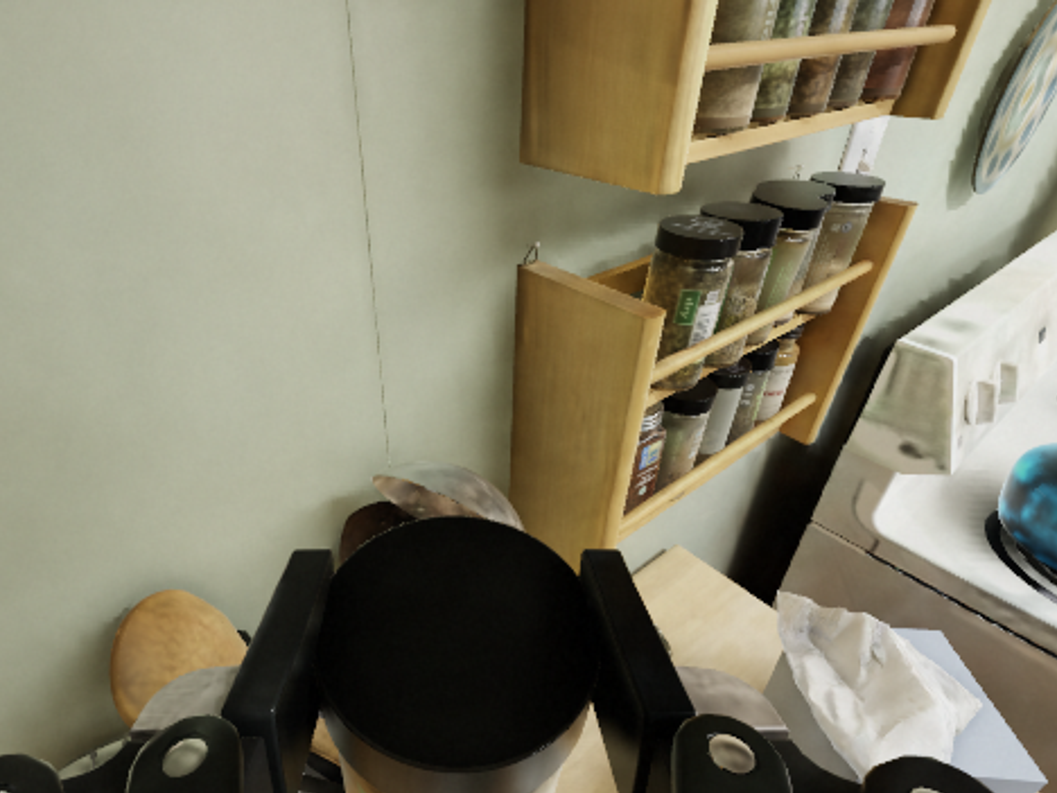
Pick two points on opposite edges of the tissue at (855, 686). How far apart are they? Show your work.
Actual size: about 8.8 cm
Edge pixels: (822, 727), (898, 635)
Apparent size = sqrt((898 - 822)^2 + (727 - 635)^2) = 119 px
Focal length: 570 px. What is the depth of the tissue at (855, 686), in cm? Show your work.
Depth = focal length * actual size / apparent size = 570 * 8.8 / 119 = 42.2 cm
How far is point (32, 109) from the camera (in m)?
0.187
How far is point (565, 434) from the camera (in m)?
0.367
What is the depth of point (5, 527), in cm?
23.8
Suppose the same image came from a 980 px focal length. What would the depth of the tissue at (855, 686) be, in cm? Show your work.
Depth = focal length * actual size / apparent size = 980 * 8.8 / 119 = 72.5 cm
